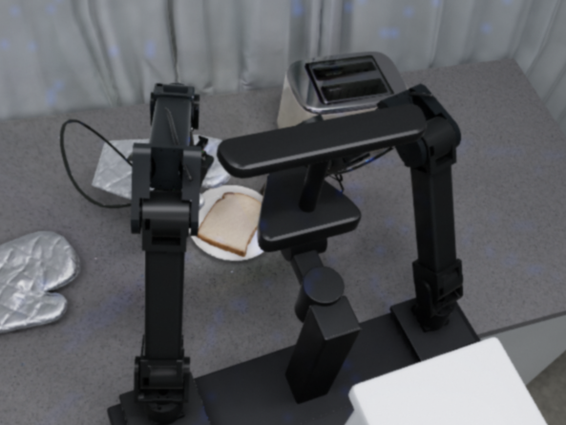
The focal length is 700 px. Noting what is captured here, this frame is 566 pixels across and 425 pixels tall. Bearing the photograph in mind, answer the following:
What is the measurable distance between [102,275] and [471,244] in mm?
784

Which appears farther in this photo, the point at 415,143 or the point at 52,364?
the point at 52,364

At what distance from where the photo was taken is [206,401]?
3.826 feet

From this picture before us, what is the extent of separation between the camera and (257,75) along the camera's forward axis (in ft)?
5.544

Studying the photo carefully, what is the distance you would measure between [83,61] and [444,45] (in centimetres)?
94.9

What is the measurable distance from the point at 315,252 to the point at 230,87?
0.756m

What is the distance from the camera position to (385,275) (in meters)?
1.466

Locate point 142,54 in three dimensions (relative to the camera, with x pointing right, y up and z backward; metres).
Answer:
(-0.300, 0.338, -1.537)

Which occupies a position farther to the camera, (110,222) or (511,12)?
(511,12)

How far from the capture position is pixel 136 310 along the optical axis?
1344 mm

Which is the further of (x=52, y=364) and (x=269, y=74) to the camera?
(x=269, y=74)

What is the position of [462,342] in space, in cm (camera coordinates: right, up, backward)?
(32.8, -23.7, -126.7)

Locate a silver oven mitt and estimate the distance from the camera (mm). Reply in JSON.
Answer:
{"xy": [9, 287], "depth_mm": 1313}

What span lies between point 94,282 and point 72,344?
132 mm

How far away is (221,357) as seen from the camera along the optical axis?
1312mm

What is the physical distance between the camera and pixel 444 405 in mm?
735

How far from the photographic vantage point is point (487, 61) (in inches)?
75.06

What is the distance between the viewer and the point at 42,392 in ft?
4.043

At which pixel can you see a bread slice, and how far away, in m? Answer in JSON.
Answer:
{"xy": [237, 228], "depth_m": 1.456}
